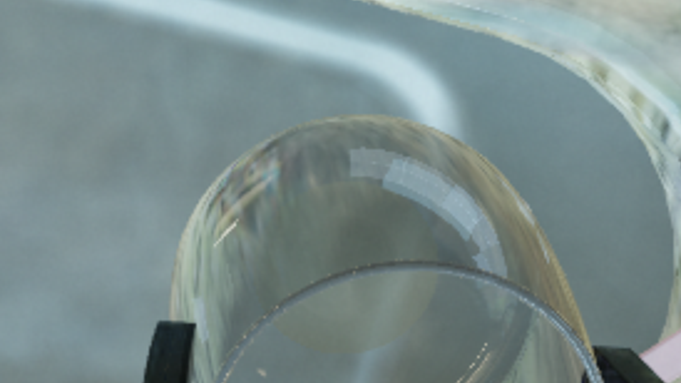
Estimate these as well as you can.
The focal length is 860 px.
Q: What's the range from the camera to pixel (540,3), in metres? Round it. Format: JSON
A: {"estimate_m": 0.24}
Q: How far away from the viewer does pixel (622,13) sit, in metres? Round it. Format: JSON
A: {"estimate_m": 0.24}
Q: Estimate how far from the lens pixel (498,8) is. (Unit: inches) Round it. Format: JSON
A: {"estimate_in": 9}
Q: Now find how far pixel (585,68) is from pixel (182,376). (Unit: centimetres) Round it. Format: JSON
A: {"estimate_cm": 16}
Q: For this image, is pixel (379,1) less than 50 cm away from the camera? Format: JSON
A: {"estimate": true}
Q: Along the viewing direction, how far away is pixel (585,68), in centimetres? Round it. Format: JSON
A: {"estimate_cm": 25}
